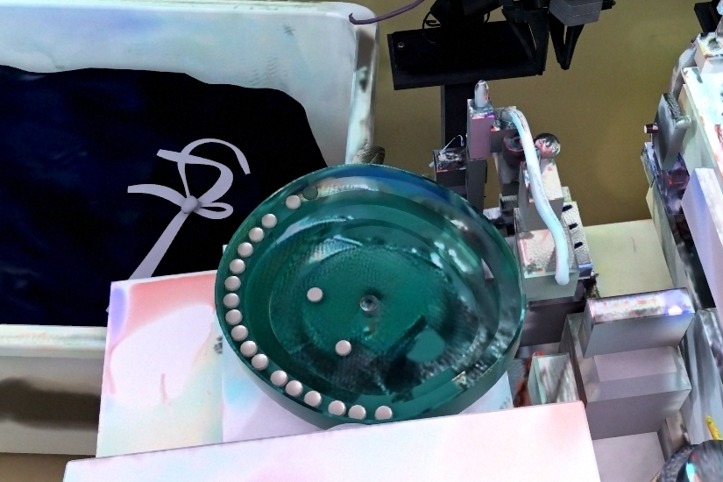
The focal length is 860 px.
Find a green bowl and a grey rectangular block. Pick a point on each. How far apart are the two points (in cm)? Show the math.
Green bowl: pixel (412, 261), depth ~ 89.2 cm
Grey rectangular block: pixel (634, 338), depth ~ 84.3 cm
Gap in the image plane ~ 23.3 cm
Depth gap = 89.2 - 84.3 = 4.9 cm
Distance = sqrt(gap in the image plane**2 + depth gap**2) = sqrt(23.3**2 + 4.9**2) = 23.8 cm
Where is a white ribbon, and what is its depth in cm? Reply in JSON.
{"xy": [224, 181], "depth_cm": 150.6}
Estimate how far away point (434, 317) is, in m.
0.86
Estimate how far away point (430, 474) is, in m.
0.54
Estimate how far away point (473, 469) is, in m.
0.55
